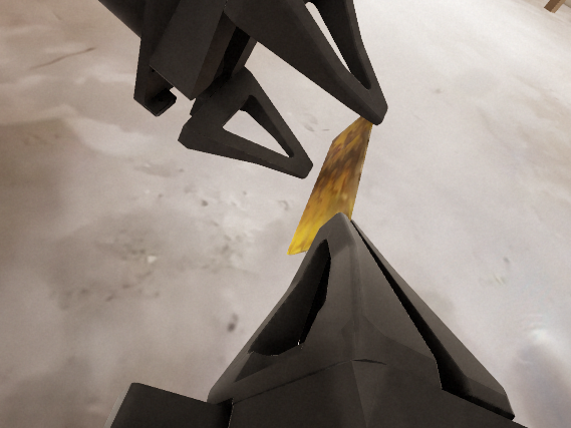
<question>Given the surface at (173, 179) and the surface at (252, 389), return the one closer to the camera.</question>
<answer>the surface at (252, 389)</answer>
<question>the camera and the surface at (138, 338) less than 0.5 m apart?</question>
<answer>yes</answer>
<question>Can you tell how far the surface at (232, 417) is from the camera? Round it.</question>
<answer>0.07 m</answer>
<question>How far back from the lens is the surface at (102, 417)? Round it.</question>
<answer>0.21 m</answer>
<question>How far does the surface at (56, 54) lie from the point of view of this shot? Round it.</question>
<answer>0.44 m</answer>
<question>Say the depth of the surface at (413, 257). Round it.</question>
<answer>0.37 m</answer>
